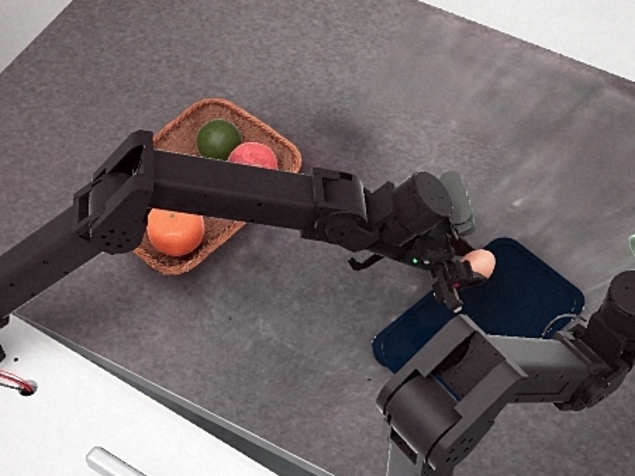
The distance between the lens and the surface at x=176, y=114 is one hundred eighty-eight centimetres.
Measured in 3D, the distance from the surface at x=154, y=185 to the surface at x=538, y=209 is sixty-four centimetres.
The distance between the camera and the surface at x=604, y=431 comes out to one hundred fifty-four centimetres.
